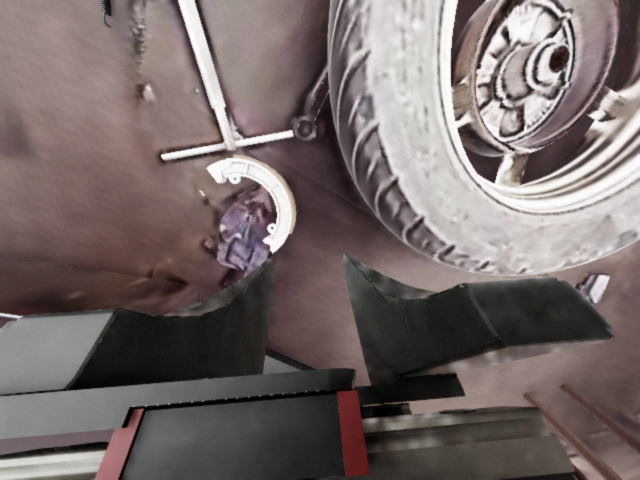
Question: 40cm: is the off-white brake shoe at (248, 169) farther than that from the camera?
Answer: No

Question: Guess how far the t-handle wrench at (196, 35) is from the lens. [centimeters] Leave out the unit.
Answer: 20.2

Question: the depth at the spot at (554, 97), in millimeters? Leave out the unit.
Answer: 227

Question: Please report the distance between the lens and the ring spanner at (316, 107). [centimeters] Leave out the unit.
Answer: 22.8

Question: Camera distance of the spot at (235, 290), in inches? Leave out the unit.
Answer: 3.6

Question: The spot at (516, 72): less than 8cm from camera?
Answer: No

